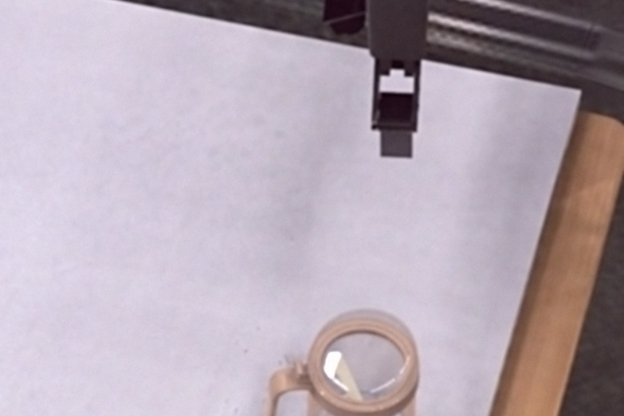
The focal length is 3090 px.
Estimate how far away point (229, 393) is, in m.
2.31
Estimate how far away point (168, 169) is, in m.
2.44
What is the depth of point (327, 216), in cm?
241.0
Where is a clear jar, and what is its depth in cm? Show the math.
Location: (346, 393)
Edges: (269, 380), (415, 399)
Apparent size = √((415 − 269)² + (399 − 380)²) = 147 px
True size ≈ 10.6 cm
Distance = focal length × true size ÷ apparent size = 3090 × 10.6 ÷ 147 = 222.8 cm
